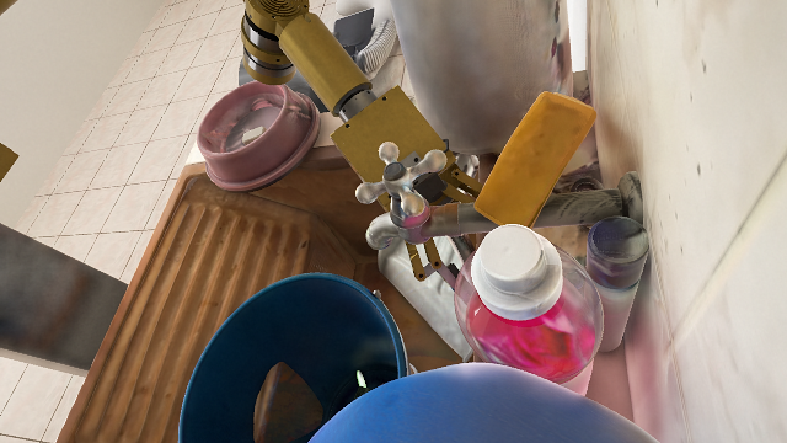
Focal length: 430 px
The longest side of the large worn yellow sponge at (542, 145) is approximately 8cm.
The range from the camera to the silver tap at (396, 188) is 27cm.
The span of the large worn yellow sponge at (542, 145) from edge to edge is 4cm.
In terms of distance to the camera, between the pink plastic bowl at (283, 144) and the large worn yellow sponge at (542, 145) the larger belongs to the pink plastic bowl.
The large worn yellow sponge at (542, 145) lies at a distance from the silver tap at (396, 188) of about 9cm.
